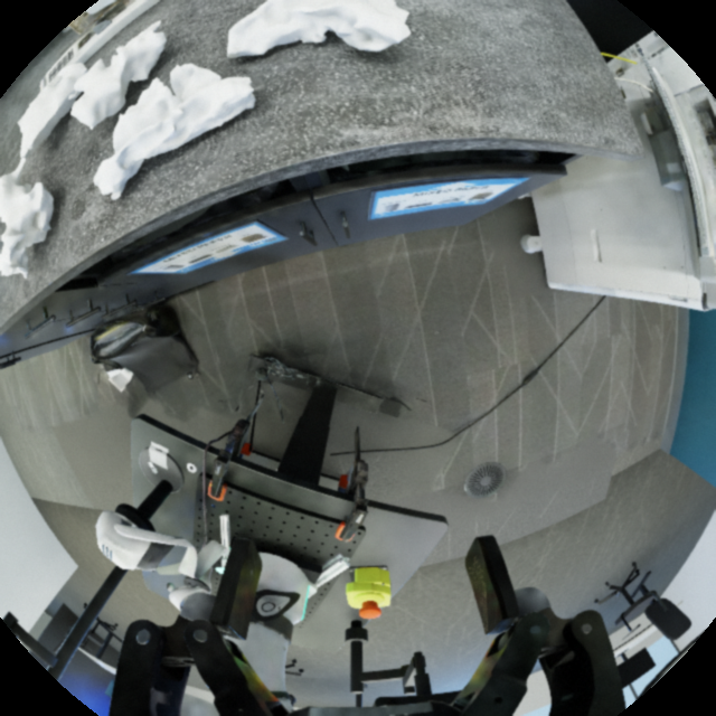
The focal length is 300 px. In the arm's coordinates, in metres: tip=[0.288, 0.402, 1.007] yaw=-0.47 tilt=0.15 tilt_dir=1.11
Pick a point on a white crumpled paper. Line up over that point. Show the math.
White crumpled paper: pixel (198, 106)
Going straight down, the gripper lands at: (359, 309)
Gap right in the image ≈ -0.148 m
Gap up in the image ≈ 0.275 m
Image right, in the arm's axes = (cos(yaw), sin(yaw)) = (cos(-0.47), sin(-0.47)) = (0.892, -0.453)
Image up, in the arm's axes = (-sin(yaw), cos(yaw)) = (0.453, 0.892)
Move = gap right × image right + gap up × image up = -0.148 × (0.892, -0.453) + 0.275 × (0.453, 0.892) = (-0.007, 0.312) m
New position = tip + move = (0.288, 0.402) + (-0.007, 0.312) = (0.281, 0.714) m
Length of the move = √((-0.007)² + 0.312²) = 0.312 m
Lined up before moving (within 0.02 m)? 0.312 ≥ 0.02, so no
